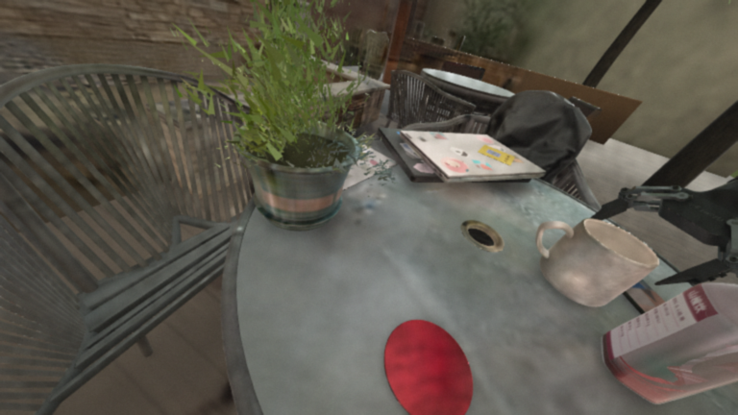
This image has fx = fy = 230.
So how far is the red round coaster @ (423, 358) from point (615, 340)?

23.2 centimeters

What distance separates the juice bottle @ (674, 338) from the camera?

21.8 centimeters

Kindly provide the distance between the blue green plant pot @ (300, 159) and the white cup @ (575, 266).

39.7 centimeters

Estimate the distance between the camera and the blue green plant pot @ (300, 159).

30.6 centimeters

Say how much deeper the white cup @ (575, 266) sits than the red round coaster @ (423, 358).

8.5 centimeters

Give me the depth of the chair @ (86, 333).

40.3 centimeters

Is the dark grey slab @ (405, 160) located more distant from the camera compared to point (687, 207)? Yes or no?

yes

